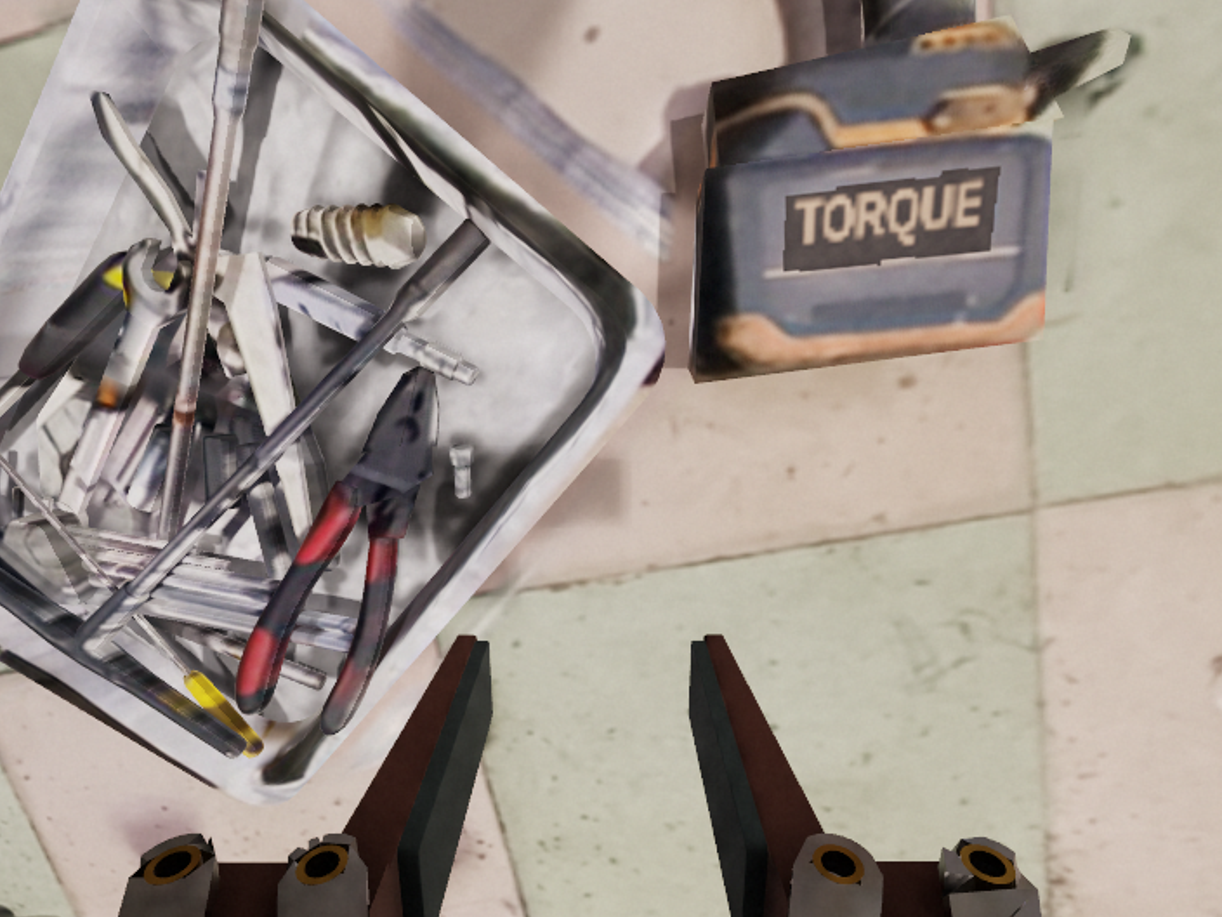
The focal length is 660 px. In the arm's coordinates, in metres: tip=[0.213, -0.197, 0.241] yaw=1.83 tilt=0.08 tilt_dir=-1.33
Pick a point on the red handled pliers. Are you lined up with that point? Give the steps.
Red handled pliers: pixel (400, 426)
Spot straight below the gripper: (627, 479)
Offset right in the image ≈ -0.104 m
Offset up in the image ≈ 0.028 m
Image right, in the arm's axes = (cos(yaw), sin(yaw)) = (cos(1.83), sin(1.83)) = (-0.256, 0.967)
Image up, in the arm's axes = (-sin(yaw), cos(yaw)) = (-0.967, -0.256)
Move = offset right · image right + offset up · image up = -0.104 · (-0.256, 0.967) + 0.028 · (-0.967, -0.256) = (0.000, -0.108) m
New position = tip + move = (0.213, -0.197) + (0.000, -0.108) = (0.213, -0.305) m
Length of the move = √(0.000² + (-0.108)²) = 0.108 m
Lined up (within 0.02 m)? 0.108 ≥ 0.02, so no
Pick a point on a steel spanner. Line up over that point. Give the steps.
Steel spanner: pixel (139, 303)
Spot straight below the gripper: (627, 479)
Offset right in the image ≈ -0.212 m
Offset up in the image ≈ 0.083 m
Image right, in the arm's axes = (cos(yaw), sin(yaw)) = (cos(1.83), sin(1.83)) = (-0.256, 0.967)
Image up, in the arm's axes = (-sin(yaw), cos(yaw)) = (-0.967, -0.256)
Move = offset right · image right + offset up · image up = -0.212 · (-0.256, 0.967) + 0.083 · (-0.967, -0.256) = (-0.026, -0.226) m
New position = tip + move = (0.213, -0.197) + (-0.026, -0.226) = (0.187, -0.423) m
Length of the move = √((-0.026)² + (-0.226)²) = 0.227 m
Lined up already (within 0.02 m)? 0.227 ≥ 0.02, so no
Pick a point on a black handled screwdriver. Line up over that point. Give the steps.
Black handled screwdriver: pixel (91, 313)
Spot straight below the gripper: (627, 479)
Offset right in the image ≈ -0.237 m
Offset up in the image ≈ 0.079 m
Image right, in the arm's axes = (cos(yaw), sin(yaw)) = (cos(1.83), sin(1.83)) = (-0.256, 0.967)
Image up, in the arm's axes = (-sin(yaw), cos(yaw)) = (-0.967, -0.256)
Move = offset right · image right + offset up · image up = -0.237 · (-0.256, 0.967) + 0.079 · (-0.967, -0.256) = (-0.016, -0.249) m
New position = tip + move = (0.213, -0.197) + (-0.016, -0.249) = (0.197, -0.446) m
Length of the move = √((-0.016)² + (-0.249)²) = 0.250 m
Lined up already (within 0.02 m)? 0.250 ≥ 0.02, so no
